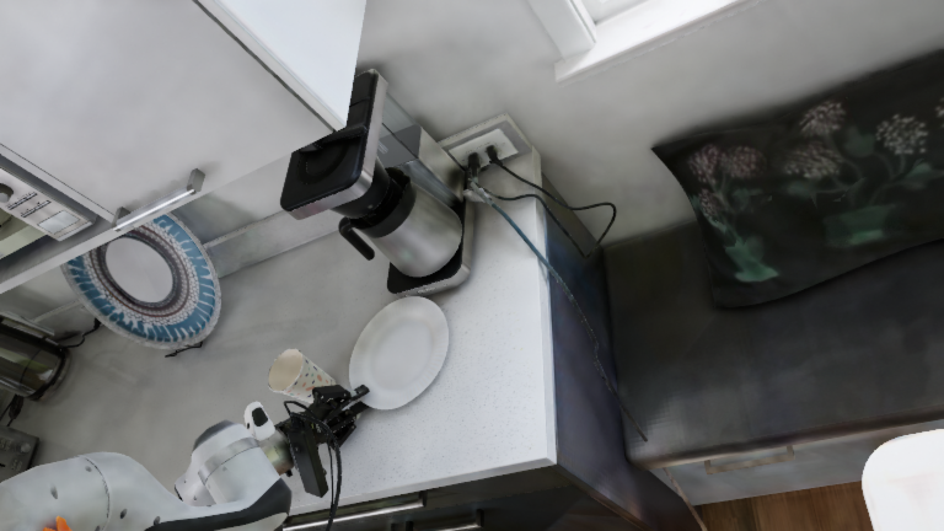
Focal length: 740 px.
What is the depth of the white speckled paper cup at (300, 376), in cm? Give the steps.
Real size ≈ 7.6 cm
Edge pixels: (285, 394), (313, 362)
Size in pixels = √((313 - 285)² + (394 - 362)²) = 43 px
Depth = focal length × real size / size in pixels = 740 × 7.6 / 43 = 130.8 cm
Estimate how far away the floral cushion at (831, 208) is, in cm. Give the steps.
Real size ≈ 31.5 cm
Edge pixels: (799, 108), (851, 269)
Size in pixels = √((851 - 799)² + (269 - 108)²) = 169 px
Depth = focal length × real size / size in pixels = 740 × 31.5 / 169 = 137.9 cm
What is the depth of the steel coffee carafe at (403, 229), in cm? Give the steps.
Real size ≈ 14.4 cm
Edge pixels: (382, 254), (433, 195)
Size in pixels = √((433 - 382)² + (254 - 195)²) = 78 px
Depth = focal length × real size / size in pixels = 740 × 14.4 / 78 = 136.6 cm
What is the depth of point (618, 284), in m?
1.676
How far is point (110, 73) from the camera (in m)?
0.871
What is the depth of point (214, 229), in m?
1.737
